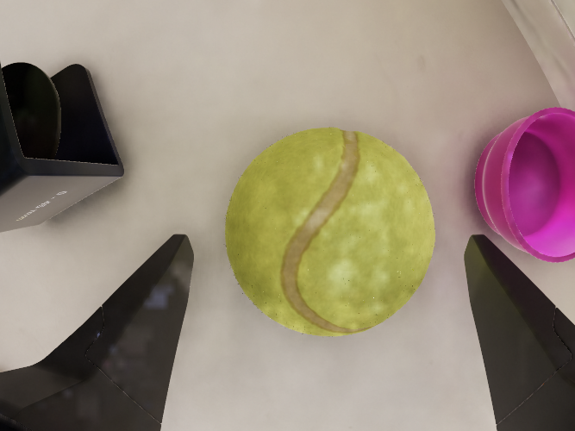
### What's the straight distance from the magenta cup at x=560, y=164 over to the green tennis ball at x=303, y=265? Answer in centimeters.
13.1

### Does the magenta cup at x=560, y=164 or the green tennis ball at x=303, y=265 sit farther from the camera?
magenta cup

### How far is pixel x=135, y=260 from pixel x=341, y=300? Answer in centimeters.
9.5

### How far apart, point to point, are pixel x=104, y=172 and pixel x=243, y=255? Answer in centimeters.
6.4

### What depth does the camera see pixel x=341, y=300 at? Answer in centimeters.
8.7

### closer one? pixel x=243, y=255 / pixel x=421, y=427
pixel x=243, y=255

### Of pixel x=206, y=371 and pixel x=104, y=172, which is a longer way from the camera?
pixel x=206, y=371

